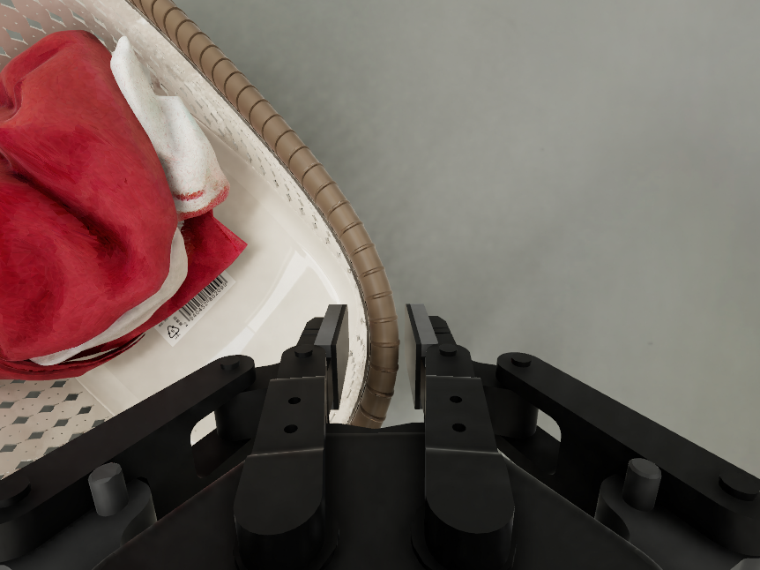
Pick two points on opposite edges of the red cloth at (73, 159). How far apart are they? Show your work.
Real size ≈ 18.5 cm
Opposite edges: (33, 380), (96, 36)
Size in pixels = √((96 − 33)² + (380 − 36)²) = 350 px
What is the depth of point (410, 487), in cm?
7.0
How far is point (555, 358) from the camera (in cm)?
27.6
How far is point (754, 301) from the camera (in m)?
0.27
